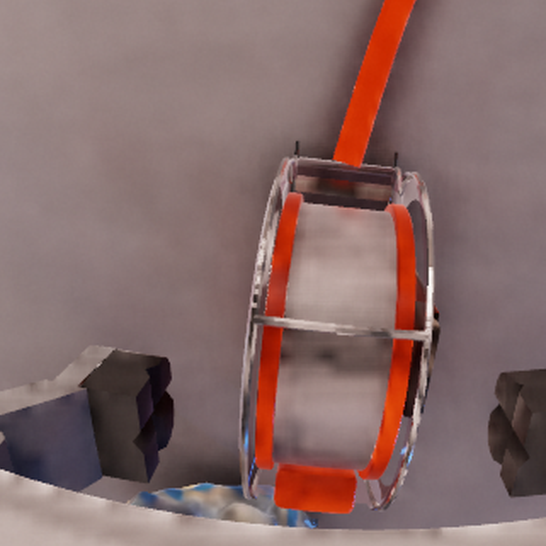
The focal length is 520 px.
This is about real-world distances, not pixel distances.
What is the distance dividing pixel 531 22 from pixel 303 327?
92 mm

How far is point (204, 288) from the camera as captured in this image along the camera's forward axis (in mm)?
130

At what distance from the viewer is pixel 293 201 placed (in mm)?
86

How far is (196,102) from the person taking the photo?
0.380ft

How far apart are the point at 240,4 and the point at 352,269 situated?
0.233 ft

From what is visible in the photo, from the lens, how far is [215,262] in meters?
0.128

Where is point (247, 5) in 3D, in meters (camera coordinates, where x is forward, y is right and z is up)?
(0.107, -0.007, 0.061)

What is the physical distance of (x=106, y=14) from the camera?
11.2cm

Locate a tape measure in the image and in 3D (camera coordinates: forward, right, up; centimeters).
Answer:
[380, 346], at (7.4, 1.5, -1.1)

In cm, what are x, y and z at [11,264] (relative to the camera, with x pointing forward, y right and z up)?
(13.6, -7.5, -0.1)

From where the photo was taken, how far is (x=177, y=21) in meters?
0.110

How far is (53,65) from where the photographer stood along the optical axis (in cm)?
11.7

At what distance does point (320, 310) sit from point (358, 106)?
2.09 inches

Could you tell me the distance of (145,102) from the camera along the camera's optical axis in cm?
11.7

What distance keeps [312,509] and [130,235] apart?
7.8cm
